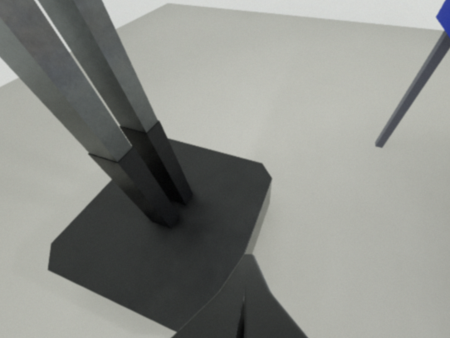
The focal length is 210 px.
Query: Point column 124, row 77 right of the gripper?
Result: no
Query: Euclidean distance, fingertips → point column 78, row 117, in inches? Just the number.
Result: 16.1
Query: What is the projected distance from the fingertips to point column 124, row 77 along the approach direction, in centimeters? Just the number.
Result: 35.2
